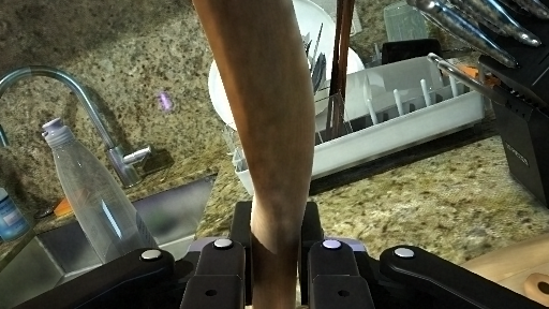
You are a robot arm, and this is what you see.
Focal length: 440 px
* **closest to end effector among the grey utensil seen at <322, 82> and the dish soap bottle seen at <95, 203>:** the dish soap bottle
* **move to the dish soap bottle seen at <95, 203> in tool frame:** left: 199 millimetres, down: 100 millimetres and forward: 303 millimetres
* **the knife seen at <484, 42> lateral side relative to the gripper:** right
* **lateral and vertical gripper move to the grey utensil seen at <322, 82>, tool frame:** right: 63 millimetres and up: 24 millimetres
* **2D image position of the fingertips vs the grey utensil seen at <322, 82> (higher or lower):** lower
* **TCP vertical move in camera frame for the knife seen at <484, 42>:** up
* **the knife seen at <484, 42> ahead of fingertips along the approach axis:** 287 millimetres
